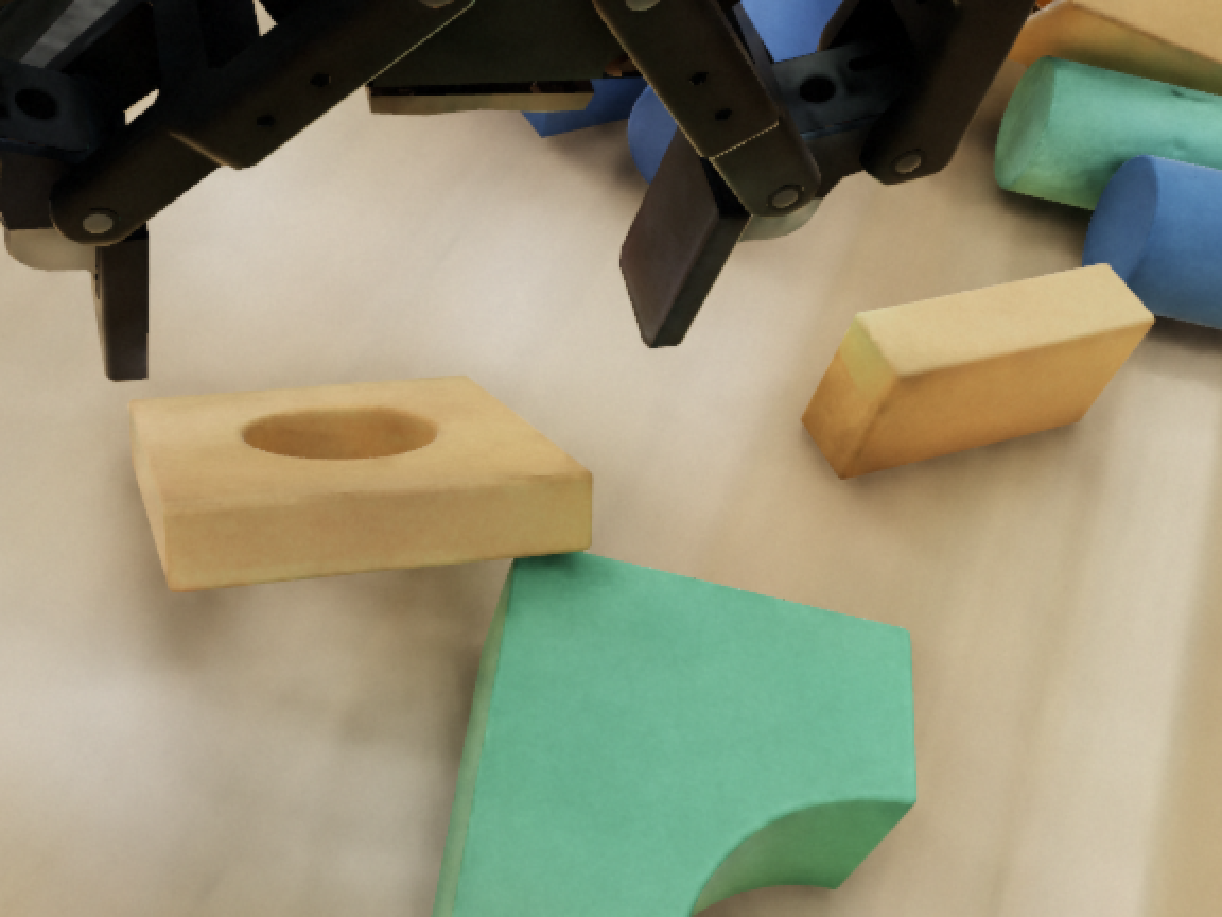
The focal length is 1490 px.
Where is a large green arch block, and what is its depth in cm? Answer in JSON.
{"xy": [635, 688], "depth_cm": 25.7}
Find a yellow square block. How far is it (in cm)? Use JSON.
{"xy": [278, 446], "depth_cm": 30.2}
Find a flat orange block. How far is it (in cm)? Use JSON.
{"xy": [1015, 383], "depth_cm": 34.1}
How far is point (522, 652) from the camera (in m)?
0.258
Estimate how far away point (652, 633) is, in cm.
26.5
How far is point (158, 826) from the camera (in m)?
0.268
